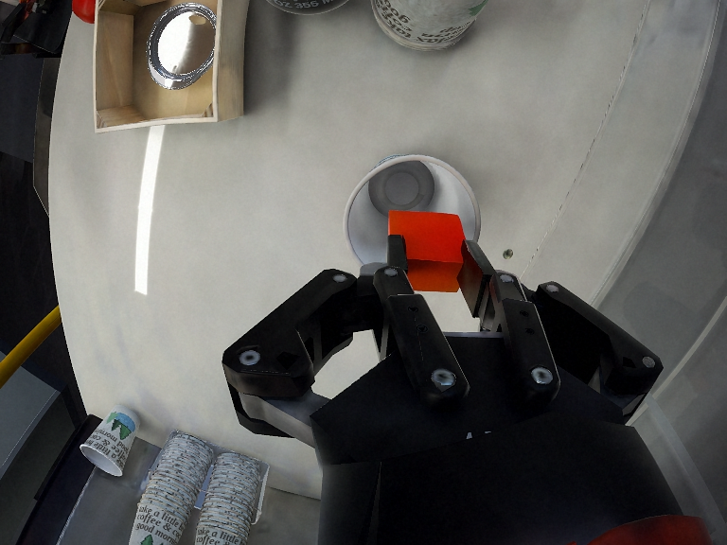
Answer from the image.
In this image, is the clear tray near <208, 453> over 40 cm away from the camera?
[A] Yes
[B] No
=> [A] Yes
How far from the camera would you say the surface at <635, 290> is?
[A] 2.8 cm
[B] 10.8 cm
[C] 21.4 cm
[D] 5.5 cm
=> [C] 21.4 cm
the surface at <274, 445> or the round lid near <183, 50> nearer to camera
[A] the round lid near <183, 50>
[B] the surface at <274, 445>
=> [A] the round lid near <183, 50>
